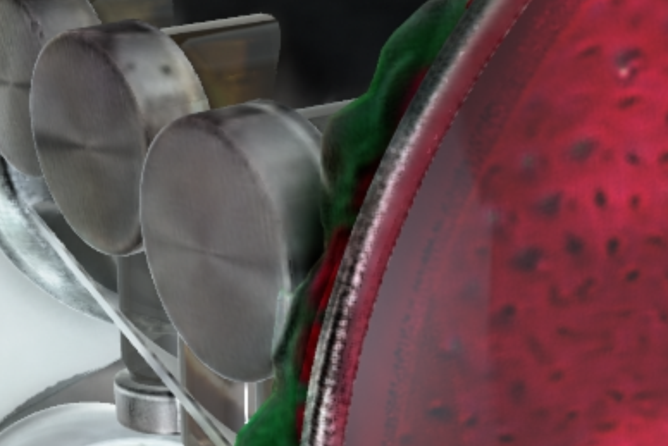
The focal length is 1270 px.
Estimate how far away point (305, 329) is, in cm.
19.7
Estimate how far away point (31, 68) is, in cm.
29.6
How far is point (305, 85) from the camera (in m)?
0.254
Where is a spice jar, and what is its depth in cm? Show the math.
Pixel: (221, 197)
Edges: (203, 363), (254, 100)
Size in pixels = √((254 − 203)² + (363 − 100)²) = 268 px
Real size ≈ 4.7 cm
Depth = focal length × real size / size in pixels = 1270 × 4.7 / 268 = 22.3 cm
